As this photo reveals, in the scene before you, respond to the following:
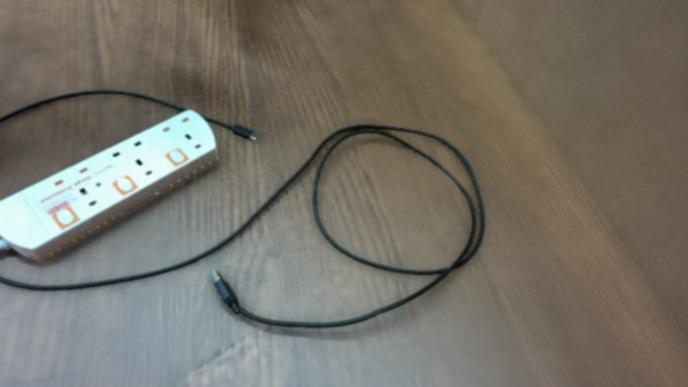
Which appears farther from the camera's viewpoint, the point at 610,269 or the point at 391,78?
the point at 391,78

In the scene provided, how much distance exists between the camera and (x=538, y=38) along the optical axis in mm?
538

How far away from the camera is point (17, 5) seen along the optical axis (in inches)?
21.66

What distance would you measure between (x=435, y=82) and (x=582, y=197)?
0.235 metres

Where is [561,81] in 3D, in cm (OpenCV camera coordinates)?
(26.7, -13.7, 50.7)

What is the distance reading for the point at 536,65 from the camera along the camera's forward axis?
546mm

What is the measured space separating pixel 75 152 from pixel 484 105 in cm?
48.9

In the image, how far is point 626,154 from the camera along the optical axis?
433 millimetres

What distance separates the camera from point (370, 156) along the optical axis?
0.472 meters

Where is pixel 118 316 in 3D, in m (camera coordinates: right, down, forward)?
(-0.184, 0.100, 0.334)

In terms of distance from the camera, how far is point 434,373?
34.1 cm

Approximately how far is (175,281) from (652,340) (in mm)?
438

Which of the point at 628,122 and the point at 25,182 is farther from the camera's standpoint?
the point at 628,122

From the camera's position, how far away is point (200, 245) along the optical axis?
38.0 centimetres

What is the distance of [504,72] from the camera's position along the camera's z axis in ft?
1.971

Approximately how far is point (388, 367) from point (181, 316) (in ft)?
0.578

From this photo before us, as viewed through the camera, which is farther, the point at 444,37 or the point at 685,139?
the point at 444,37
